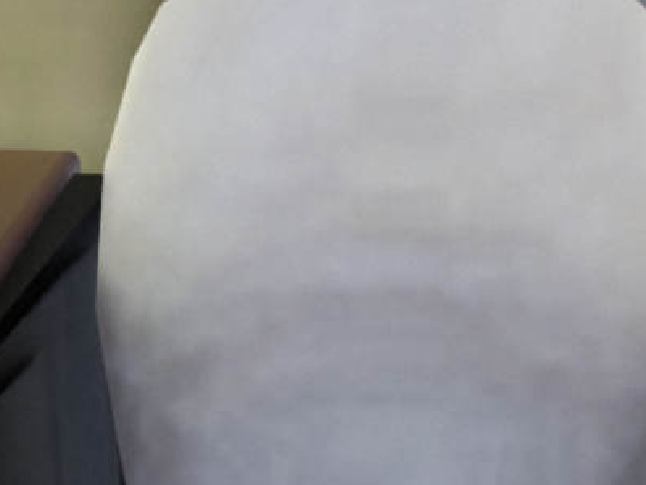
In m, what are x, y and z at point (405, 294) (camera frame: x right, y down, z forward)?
(0.003, 0.002, 0.047)

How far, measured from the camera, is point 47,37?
9.9 centimetres

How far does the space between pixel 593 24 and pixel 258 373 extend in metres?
0.02

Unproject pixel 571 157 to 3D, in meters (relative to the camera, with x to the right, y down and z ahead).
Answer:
(0.008, -0.003, 0.048)

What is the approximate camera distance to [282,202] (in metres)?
0.05

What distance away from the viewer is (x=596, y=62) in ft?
0.17

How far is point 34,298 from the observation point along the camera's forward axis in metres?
0.05

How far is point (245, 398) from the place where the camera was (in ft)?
0.16

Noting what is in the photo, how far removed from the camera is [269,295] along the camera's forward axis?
0.156ft

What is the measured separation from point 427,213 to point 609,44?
1.1 centimetres

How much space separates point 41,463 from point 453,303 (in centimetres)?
1.5

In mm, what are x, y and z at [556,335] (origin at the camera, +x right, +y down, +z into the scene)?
(8, 3, 47)

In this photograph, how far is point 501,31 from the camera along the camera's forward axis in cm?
5.1

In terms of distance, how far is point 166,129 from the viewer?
5.1cm

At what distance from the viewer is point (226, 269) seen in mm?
48
